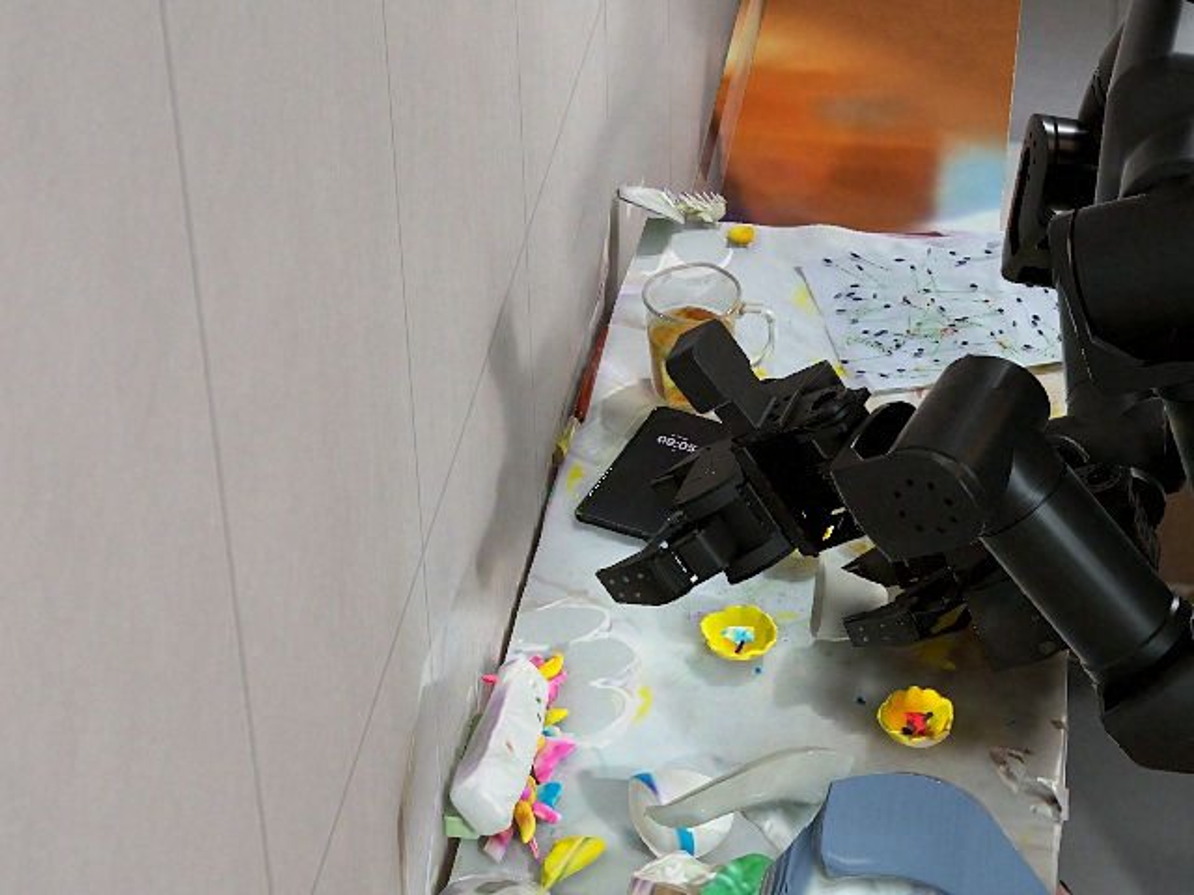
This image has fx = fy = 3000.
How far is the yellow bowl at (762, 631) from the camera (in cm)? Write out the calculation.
True span: about 6.0 cm
Edges: (701, 633), (777, 633)
Apparent span = 777 - 701 = 76 px
Distance = focal length * true span / apparent span = 3000 * 6.0 / 76 = 236.8 cm
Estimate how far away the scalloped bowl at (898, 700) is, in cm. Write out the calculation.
True span: about 5.6 cm
Edges: (878, 708), (951, 724)
Apparent span = sqrt((951 - 878)^2 + (724 - 708)^2) = 75 px
Distance = focal length * true span / apparent span = 3000 * 5.6 / 75 = 224.0 cm
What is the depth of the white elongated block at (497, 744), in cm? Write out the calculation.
True span: about 5.0 cm
Edges: (472, 734), (533, 758)
Apparent span = sqrt((533 - 472)^2 + (758 - 734)^2) = 66 px
Distance = focal length * true span / apparent span = 3000 * 5.0 / 66 = 227.3 cm
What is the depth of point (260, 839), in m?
1.640
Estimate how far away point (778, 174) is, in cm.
360.6
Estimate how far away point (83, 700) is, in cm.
130.2
